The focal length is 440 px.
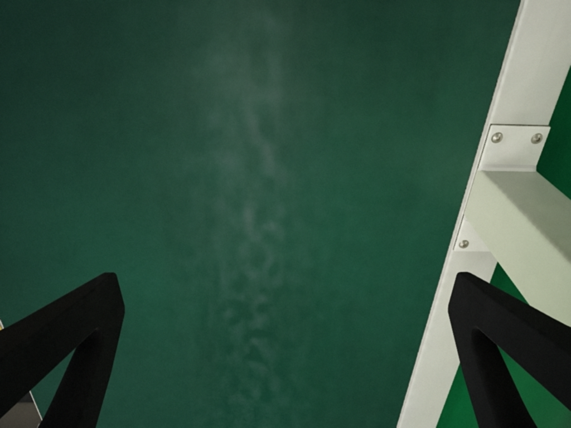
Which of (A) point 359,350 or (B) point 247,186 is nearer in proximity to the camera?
(B) point 247,186

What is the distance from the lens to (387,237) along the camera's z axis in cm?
32.5

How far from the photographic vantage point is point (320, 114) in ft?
0.895

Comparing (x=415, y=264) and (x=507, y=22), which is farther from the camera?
(x=415, y=264)

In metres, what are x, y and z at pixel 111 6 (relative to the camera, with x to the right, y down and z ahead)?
(-0.094, -0.112, 0.236)

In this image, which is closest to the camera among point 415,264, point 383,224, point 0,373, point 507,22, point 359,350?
point 0,373

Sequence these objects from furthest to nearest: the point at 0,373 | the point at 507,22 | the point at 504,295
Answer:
the point at 507,22
the point at 504,295
the point at 0,373

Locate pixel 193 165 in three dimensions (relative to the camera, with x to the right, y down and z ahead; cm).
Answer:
(-6.0, -3.2, 28.8)

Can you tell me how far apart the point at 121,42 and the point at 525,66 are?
237 millimetres

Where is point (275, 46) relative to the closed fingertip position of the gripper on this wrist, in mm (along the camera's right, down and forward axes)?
(-6, -117, 132)

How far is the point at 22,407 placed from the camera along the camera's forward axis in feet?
3.444

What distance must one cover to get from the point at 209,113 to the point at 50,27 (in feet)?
0.317

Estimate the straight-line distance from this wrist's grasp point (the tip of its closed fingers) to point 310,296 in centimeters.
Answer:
23.9

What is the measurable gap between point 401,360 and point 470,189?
7.04 inches

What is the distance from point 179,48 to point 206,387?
0.301 metres

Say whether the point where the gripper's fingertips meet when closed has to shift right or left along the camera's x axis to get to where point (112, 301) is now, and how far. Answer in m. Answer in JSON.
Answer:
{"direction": "left", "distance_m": 0.045}

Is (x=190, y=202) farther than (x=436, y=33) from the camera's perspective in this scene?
Yes

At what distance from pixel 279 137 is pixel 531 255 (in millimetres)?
161

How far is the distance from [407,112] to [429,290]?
0.507ft

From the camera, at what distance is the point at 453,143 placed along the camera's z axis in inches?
11.30

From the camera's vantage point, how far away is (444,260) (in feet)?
1.112

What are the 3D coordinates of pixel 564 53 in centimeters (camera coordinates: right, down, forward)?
(16.5, -9.5, 25.8)

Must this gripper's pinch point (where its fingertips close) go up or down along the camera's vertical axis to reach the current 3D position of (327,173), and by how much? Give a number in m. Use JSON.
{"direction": "up", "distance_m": 0.048}

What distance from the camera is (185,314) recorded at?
1.174 feet

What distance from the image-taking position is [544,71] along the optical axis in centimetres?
26.3

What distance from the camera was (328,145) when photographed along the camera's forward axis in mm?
284

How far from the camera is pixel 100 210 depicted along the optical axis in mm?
303
